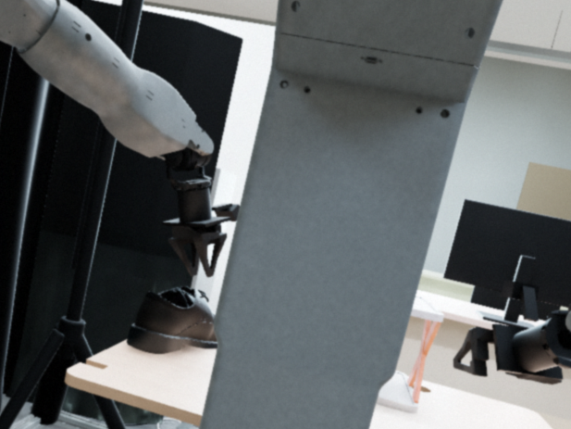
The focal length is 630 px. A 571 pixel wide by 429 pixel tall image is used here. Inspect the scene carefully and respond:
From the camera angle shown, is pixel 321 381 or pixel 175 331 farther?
pixel 175 331

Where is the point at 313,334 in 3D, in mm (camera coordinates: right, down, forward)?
(27, 118, 611)

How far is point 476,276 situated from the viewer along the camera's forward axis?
2615mm

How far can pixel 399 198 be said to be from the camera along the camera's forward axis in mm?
604

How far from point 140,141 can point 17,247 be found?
4.128 ft

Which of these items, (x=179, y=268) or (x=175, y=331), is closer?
(x=175, y=331)

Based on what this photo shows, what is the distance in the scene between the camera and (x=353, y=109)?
61.0 cm

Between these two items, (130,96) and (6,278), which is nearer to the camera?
(130,96)

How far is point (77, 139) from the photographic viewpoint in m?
2.397

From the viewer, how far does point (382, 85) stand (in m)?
0.605

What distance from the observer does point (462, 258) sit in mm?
2624

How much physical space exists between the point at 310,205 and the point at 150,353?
1.891 feet

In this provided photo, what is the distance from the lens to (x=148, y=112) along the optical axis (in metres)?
0.941

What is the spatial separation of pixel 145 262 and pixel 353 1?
1974mm

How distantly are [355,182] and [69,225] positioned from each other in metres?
2.012

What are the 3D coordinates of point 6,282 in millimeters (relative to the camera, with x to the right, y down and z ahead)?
(-929, 222, 1993)

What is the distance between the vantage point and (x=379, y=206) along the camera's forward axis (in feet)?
1.987
